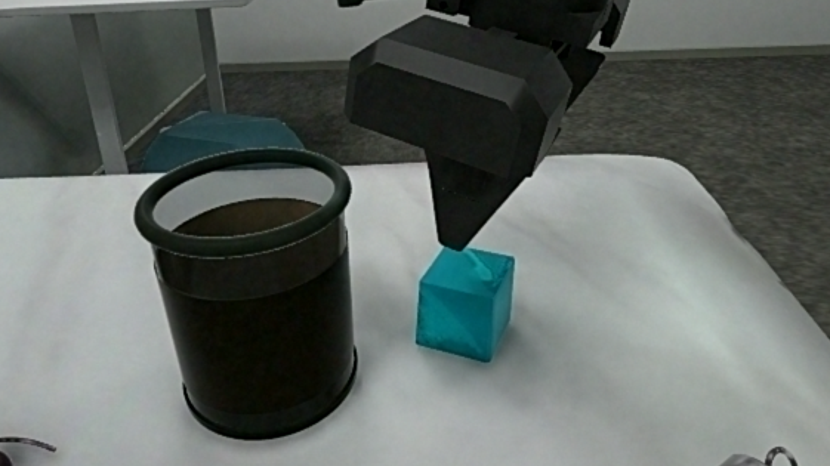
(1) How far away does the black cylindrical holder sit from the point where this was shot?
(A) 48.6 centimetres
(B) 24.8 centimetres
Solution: (B)
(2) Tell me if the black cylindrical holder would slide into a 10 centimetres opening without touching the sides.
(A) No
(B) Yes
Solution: (B)
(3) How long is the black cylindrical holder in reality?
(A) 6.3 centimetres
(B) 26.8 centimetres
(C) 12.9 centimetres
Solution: (C)
